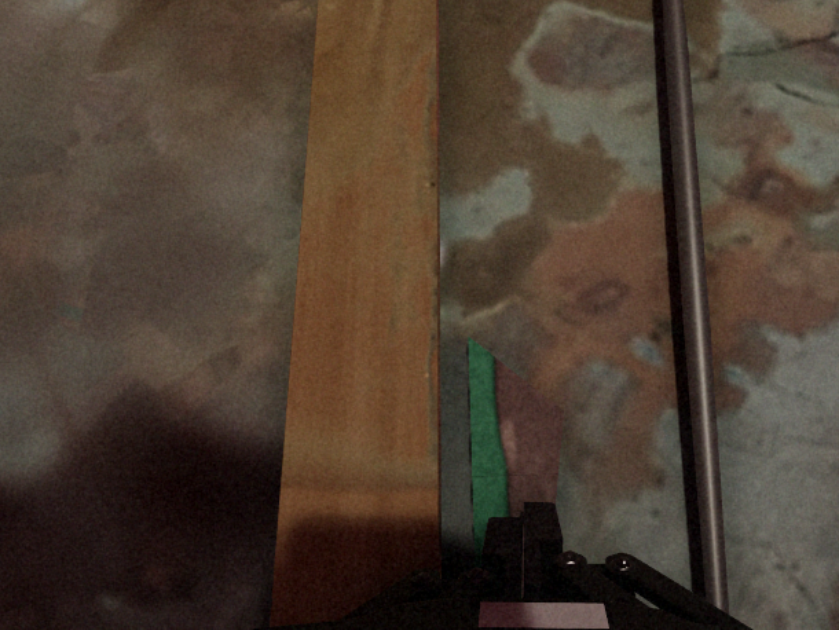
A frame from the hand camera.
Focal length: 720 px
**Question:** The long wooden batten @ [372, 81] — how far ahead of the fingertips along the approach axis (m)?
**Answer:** 0.053 m.

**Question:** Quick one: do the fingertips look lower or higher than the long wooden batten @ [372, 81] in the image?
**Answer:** Lower.

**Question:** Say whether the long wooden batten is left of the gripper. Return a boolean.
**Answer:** True

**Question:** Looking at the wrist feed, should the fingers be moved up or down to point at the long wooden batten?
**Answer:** Up.

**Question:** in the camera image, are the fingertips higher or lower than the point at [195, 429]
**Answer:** Lower.

